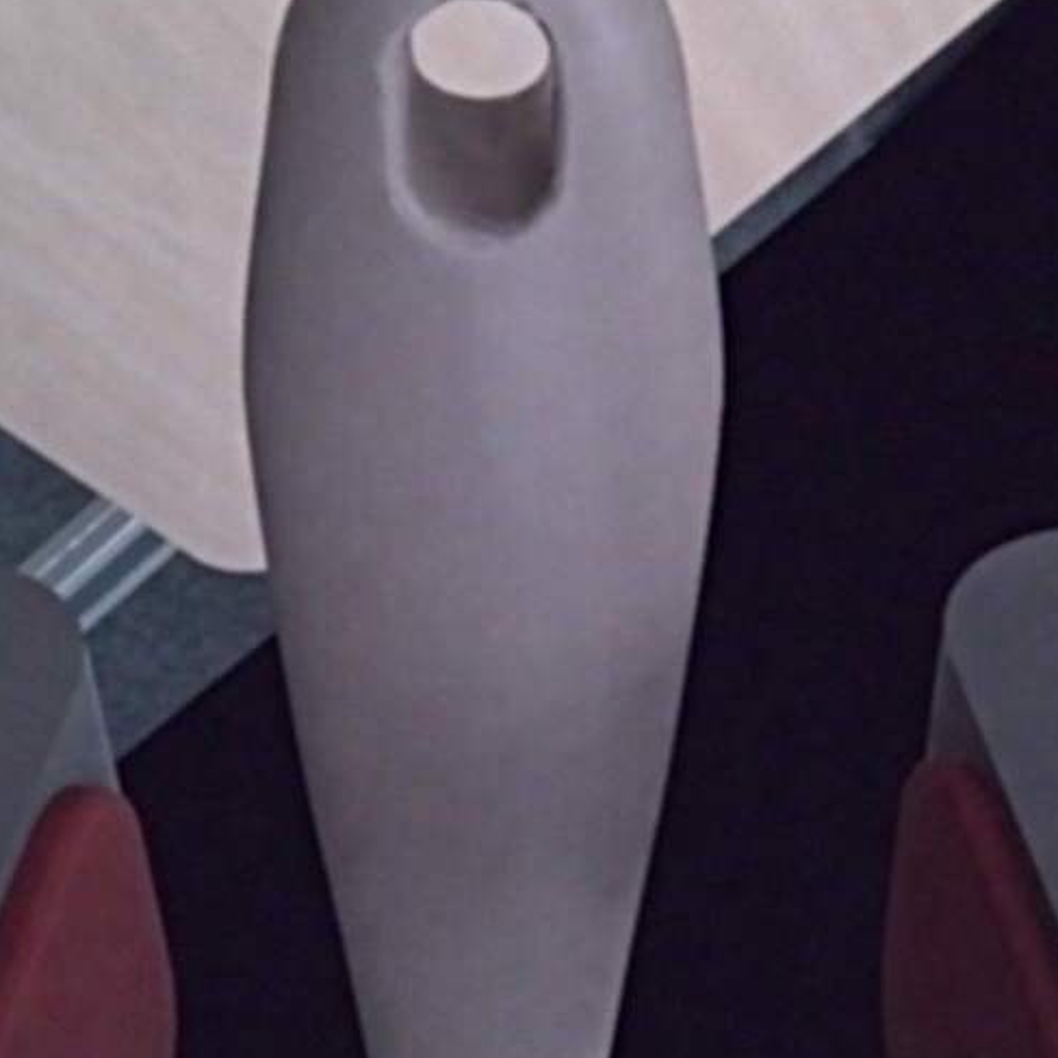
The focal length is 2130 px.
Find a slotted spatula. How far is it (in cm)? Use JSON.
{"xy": [497, 428], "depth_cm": 11.2}
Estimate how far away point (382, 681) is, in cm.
12.8
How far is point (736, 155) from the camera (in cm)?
50.9
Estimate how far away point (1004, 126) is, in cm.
150.1
